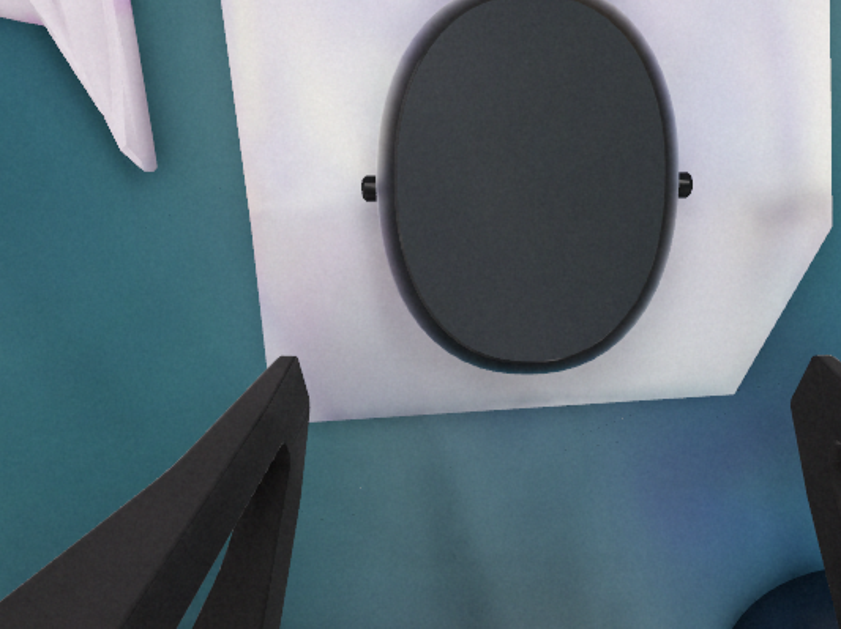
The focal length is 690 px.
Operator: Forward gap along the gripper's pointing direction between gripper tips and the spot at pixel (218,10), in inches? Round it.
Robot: around 4in
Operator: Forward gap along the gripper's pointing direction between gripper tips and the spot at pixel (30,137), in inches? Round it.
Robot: around 3in
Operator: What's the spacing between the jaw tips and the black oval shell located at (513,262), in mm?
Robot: around 42mm
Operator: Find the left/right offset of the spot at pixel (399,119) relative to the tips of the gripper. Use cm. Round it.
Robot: left by 3cm
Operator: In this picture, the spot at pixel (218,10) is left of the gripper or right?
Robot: left
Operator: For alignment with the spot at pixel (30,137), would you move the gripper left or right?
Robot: left
